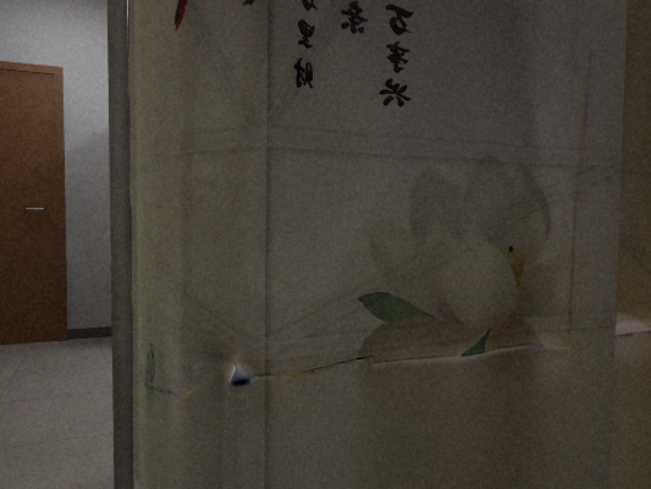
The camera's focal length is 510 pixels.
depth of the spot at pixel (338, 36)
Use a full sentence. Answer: The distance between the camera and the spot at pixel (338, 36) comes out to 730 millimeters.
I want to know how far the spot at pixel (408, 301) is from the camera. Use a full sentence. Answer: From the viewpoint of this photo, the spot at pixel (408, 301) is 786 millimeters away.
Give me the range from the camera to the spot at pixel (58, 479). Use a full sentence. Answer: In this image, the depth of the spot at pixel (58, 479) is roughly 1827 millimeters.
